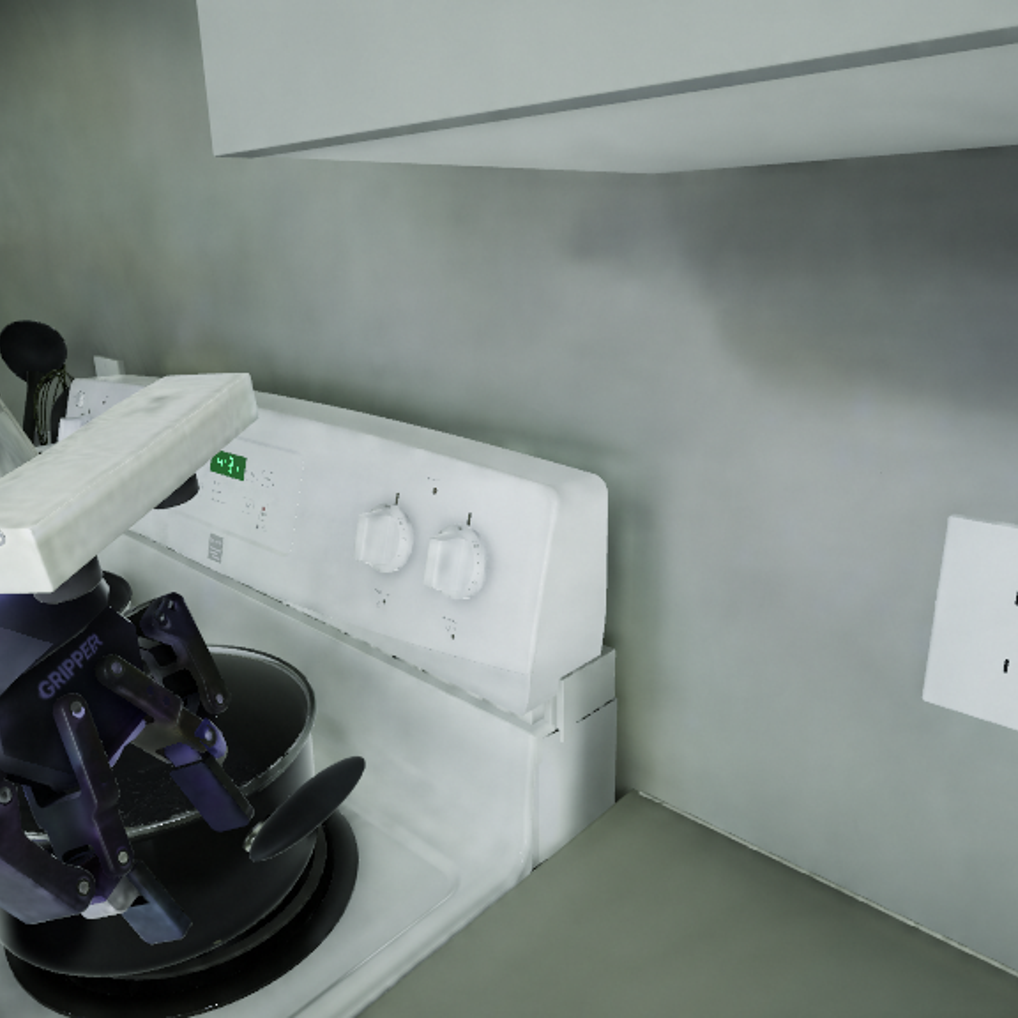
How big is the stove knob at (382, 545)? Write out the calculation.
Physical size ≈ 5.0 cm
Opposite edges: (379, 570), (389, 503)
Apparent size = sqrt((389 - 379)^2 + (570 - 503)^2) = 68 px
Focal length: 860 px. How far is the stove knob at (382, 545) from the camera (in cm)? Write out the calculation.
Depth = focal length * physical size / apparent size = 860 * 5.0 / 68 = 63.2 cm
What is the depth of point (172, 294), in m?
1.01
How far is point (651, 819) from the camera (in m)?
0.65
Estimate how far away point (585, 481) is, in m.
0.57
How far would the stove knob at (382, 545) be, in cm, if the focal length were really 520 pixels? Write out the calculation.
Depth = focal length * physical size / apparent size = 520 * 5.0 / 68 = 38.2 cm
